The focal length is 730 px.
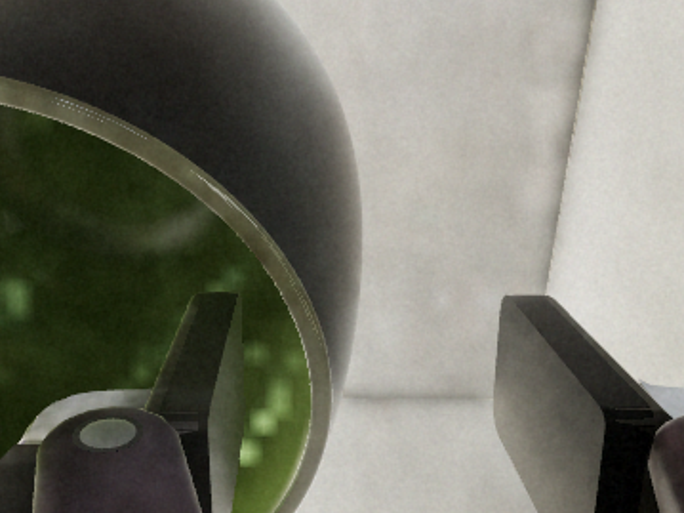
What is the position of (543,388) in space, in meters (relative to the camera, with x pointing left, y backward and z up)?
(-0.024, -0.089, -0.016)

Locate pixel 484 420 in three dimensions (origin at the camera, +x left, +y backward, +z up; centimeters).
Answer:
(-8.2, -42.2, -9.4)

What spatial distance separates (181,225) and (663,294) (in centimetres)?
17.7

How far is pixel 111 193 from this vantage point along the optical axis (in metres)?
0.188

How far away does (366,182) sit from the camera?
377mm

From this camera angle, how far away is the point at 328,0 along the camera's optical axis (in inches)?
13.24

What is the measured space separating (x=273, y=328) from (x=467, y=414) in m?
0.285

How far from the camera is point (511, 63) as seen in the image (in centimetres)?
35.2

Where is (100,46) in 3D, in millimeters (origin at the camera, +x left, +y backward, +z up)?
(26, -77, 23)

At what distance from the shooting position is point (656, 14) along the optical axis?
277 mm

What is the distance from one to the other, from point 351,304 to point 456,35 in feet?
0.892

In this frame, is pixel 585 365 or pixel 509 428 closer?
pixel 585 365

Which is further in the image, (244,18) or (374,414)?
(374,414)

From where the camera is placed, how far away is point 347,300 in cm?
9.9

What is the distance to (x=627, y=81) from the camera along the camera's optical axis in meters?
0.302

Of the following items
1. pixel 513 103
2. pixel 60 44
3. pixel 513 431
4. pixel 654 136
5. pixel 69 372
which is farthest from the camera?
pixel 513 103

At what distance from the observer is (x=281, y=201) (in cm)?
8.4

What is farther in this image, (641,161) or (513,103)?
(513,103)

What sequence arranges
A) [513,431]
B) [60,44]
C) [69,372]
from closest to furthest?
[60,44] < [513,431] < [69,372]

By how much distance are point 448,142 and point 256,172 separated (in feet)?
0.973

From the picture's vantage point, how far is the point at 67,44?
75 millimetres

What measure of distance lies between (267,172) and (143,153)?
16mm

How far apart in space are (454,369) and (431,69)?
17.6 cm
